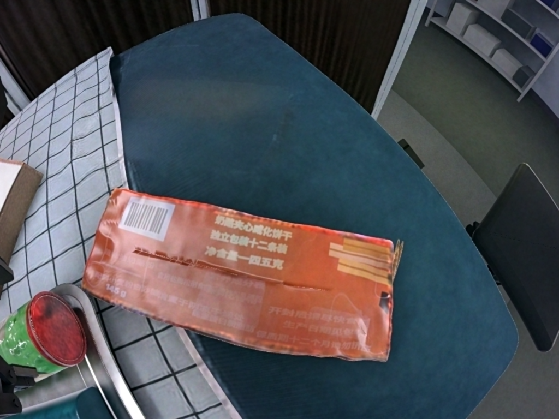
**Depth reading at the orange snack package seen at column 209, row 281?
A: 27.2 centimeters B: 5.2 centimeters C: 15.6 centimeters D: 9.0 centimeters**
C

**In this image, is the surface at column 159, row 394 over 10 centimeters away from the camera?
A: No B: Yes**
B

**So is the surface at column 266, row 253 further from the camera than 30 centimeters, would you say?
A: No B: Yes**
A

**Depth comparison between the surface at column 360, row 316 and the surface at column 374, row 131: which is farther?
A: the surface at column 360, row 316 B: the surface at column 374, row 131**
B

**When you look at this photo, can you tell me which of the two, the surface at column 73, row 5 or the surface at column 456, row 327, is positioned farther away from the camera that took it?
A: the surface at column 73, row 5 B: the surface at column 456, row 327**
A

